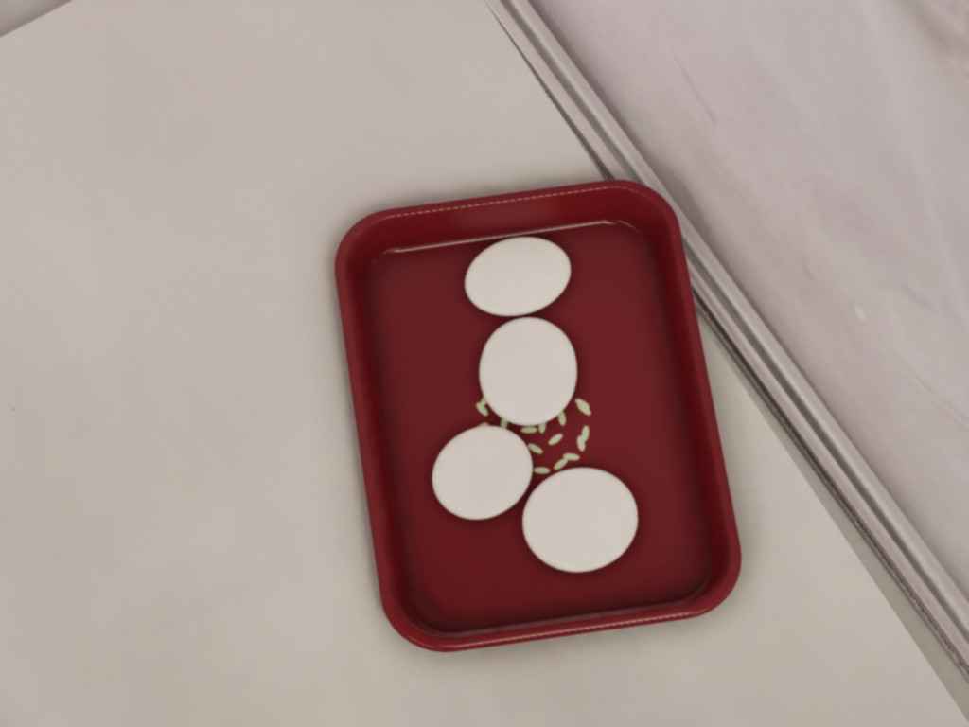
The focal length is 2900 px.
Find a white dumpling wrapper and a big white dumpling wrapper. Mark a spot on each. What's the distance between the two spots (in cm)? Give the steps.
White dumpling wrapper: pixel (535, 359), depth: about 148.5 cm
Big white dumpling wrapper: pixel (560, 530), depth: about 145.2 cm
Offset in the image plane: about 8.7 cm
Depth offset = 148.5 - 145.2 = 3.3 cm
Straight-line distance = sqrt(offset in the image plane^2 + depth offset^2) = sqrt(8.7^2 + 3.3^2) = 9.3 cm
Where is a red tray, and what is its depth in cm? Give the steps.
Pixel: (404, 291)
Opposite edges: (506, 193), (569, 635)
Apparent size = sqrt((569 - 506)^2 + (635 - 193)^2) = 446 px
True size: about 23.7 cm
Depth = focal length * true size / apparent size = 2900 * 23.7 / 446 = 154.1 cm
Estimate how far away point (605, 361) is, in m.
1.489
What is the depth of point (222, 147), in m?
1.535
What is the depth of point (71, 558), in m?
1.452
